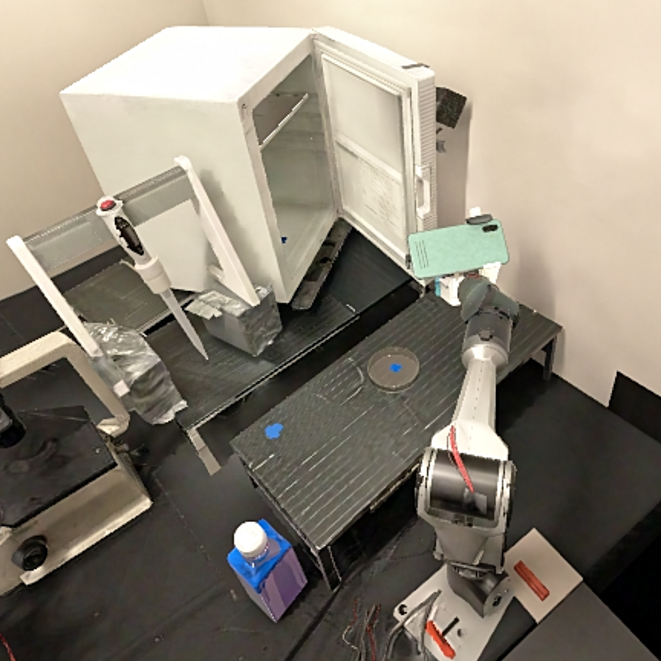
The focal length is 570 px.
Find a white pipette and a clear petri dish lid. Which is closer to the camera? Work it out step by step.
White pipette: at (152, 273), depth ≈ 89.0 cm
Clear petri dish lid: at (397, 374), depth ≈ 100.6 cm
Compare the depths: 89.0 < 100.6
Answer: white pipette
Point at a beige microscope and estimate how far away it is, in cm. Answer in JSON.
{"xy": [55, 453], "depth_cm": 94.3}
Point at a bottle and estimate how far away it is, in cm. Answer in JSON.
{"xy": [279, 571], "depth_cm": 82.9}
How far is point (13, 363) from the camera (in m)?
0.831
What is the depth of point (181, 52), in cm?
106.6
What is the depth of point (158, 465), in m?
1.114
